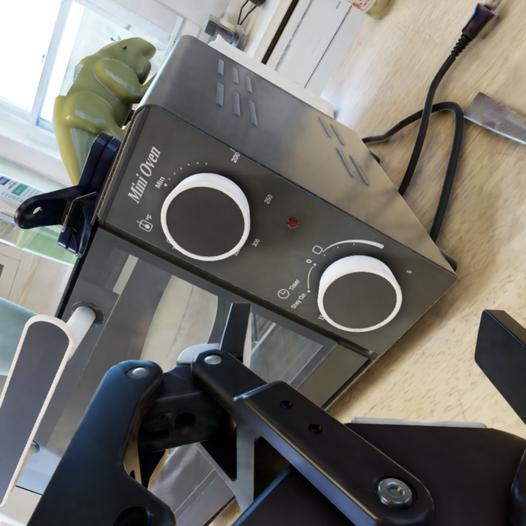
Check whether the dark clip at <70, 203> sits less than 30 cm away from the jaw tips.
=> Yep.
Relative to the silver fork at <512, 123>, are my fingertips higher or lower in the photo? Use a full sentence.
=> The fingertips are lower in the photo.
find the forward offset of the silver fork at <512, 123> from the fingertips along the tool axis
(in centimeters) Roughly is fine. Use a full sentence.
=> The gripper's remaining advance to be level with the silver fork at <512, 123> is 13 cm.
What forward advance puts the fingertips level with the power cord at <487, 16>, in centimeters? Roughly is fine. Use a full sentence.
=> Only counting the approach direction, the power cord at <487, 16> is forward of the fingertip plane by 21 cm.
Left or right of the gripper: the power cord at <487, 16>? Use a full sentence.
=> Relative to the end effector, the power cord at <487, 16> falls on the right.
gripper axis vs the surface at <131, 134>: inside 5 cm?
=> Nope.
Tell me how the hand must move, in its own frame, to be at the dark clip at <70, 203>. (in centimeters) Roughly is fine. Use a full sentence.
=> The hand-frame displacement from the fingertips to the dark clip at <70, 203> is 15 cm to the left, 3 cm up and 8 cm forward.
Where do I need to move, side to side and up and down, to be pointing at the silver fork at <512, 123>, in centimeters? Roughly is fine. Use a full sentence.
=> The end effector points straight at the silver fork at <512, 123> after shifting 11 cm to the right and 7 cm up.
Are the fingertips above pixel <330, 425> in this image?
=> Yep.
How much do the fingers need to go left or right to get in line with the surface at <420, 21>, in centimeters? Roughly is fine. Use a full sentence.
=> I need to move sideways to line up with the surface at <420, 21>, and the move is 11 cm to the right.
